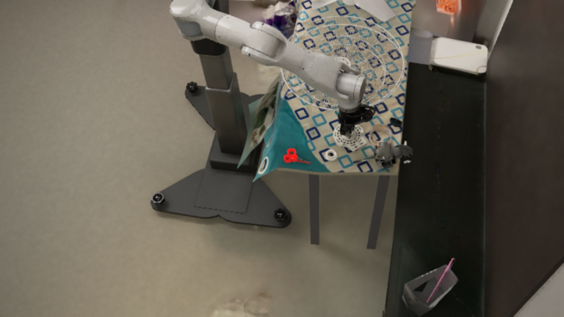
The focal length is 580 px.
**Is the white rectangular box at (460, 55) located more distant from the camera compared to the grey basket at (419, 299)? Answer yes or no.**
yes

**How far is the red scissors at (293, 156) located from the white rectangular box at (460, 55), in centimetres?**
Somewhere around 88 cm.

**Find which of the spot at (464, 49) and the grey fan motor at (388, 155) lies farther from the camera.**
The spot at (464, 49), I'd say.

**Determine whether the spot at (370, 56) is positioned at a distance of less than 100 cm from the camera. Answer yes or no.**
no

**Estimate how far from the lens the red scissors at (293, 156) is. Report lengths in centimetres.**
About 207 cm.

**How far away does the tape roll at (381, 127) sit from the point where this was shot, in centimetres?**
Roughly 210 cm from the viewpoint.

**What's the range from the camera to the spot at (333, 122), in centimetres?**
The camera is 215 cm from the spot at (333, 122).

